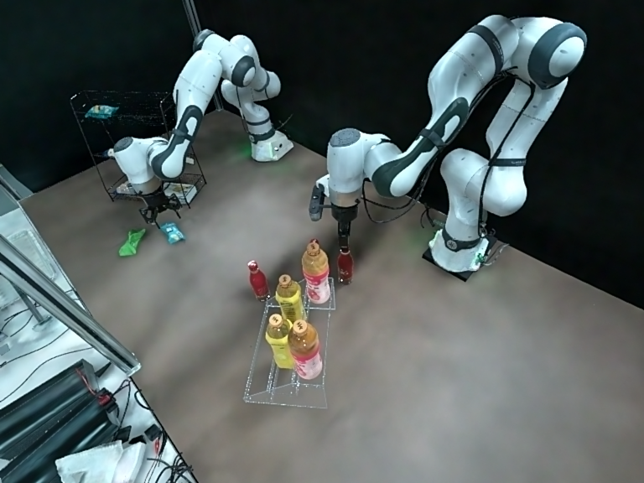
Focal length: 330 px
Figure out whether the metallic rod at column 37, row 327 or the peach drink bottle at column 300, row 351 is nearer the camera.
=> The peach drink bottle.
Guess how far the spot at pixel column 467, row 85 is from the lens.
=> 0.679m.
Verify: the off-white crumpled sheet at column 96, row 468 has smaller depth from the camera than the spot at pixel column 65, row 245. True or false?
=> True.
